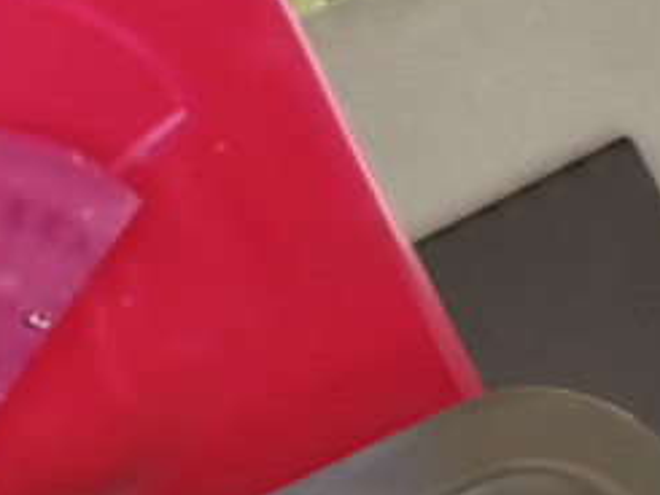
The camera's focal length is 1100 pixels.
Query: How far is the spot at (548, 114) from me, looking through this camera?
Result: Roughly 23.9 inches.
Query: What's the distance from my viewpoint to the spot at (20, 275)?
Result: Around 7.5 inches.
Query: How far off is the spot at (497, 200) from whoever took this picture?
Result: I'd say 23.1 inches.
